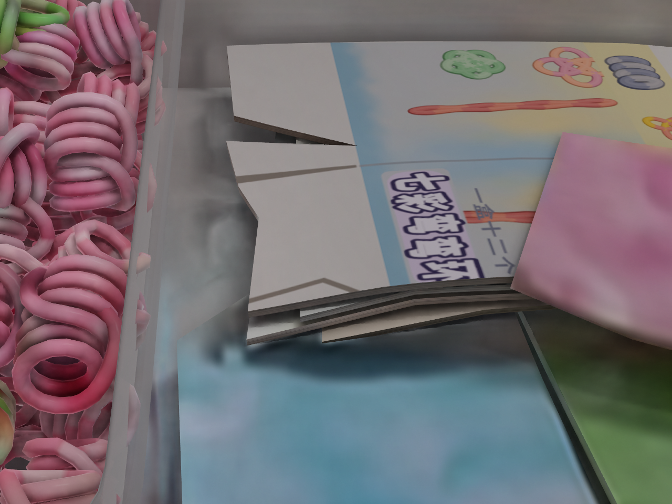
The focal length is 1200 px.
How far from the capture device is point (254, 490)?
500mm

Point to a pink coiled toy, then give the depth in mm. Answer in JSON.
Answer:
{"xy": [23, 137], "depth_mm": 516}

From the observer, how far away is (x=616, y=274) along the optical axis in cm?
57.0

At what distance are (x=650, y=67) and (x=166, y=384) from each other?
0.374 metres

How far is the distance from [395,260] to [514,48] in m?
0.245

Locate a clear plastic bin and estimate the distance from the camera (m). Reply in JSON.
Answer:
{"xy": [134, 387], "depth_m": 0.386}

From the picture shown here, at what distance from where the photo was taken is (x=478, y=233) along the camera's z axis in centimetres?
59.5

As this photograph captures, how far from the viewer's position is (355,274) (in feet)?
1.876

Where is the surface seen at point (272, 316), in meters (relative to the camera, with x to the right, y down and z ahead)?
(-0.030, 0.031, 0.573)

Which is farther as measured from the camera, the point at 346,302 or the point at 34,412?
the point at 346,302

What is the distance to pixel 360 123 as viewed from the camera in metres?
0.680

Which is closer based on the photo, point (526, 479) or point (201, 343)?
point (526, 479)

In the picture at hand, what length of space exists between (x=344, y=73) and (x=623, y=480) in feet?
1.038

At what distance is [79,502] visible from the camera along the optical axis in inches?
15.81

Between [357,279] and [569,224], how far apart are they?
0.113 metres

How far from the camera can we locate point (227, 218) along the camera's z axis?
0.683m

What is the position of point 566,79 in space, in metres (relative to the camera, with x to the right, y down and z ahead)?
(0.141, -0.105, 0.734)

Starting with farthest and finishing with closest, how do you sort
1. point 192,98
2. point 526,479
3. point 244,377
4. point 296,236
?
point 192,98, point 296,236, point 244,377, point 526,479

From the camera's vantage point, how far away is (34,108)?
22.66 inches
